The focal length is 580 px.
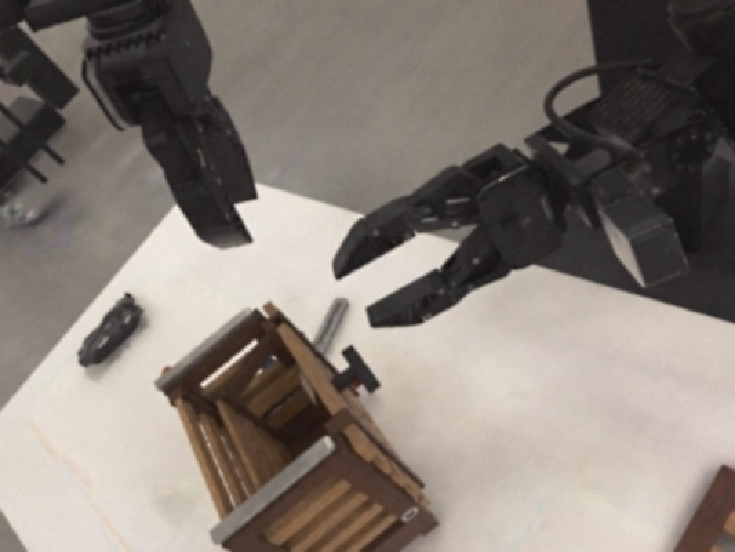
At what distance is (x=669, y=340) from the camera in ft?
1.816

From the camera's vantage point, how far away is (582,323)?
0.596 m

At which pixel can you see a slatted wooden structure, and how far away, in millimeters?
[699,533], 450 millimeters

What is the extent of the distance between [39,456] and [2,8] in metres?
0.689

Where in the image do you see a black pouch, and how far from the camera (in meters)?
(109,337), 0.841 meters

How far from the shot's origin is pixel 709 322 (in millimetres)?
549

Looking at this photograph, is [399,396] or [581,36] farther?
[581,36]

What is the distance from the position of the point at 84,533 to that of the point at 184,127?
0.573 metres

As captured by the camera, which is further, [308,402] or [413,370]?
[413,370]

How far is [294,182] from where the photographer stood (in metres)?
2.175

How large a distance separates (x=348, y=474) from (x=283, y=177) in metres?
1.919

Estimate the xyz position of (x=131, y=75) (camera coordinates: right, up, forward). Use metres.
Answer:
(-0.132, 0.112, 0.317)

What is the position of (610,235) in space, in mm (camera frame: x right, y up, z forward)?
(150, 25, 364)

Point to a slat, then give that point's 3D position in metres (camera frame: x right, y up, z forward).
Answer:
(310, 371), at (-0.043, -0.072, 0.434)

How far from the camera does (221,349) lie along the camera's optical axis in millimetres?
477

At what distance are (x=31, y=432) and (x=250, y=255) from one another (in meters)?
0.416

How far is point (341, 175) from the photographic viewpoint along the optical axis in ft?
6.844

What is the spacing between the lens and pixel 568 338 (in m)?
0.593

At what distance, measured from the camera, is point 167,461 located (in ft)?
2.312

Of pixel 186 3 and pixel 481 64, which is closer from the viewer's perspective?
pixel 186 3

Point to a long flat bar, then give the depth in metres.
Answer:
(342,304), 0.728 metres

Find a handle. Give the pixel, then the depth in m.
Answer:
(349, 374), 0.467 m
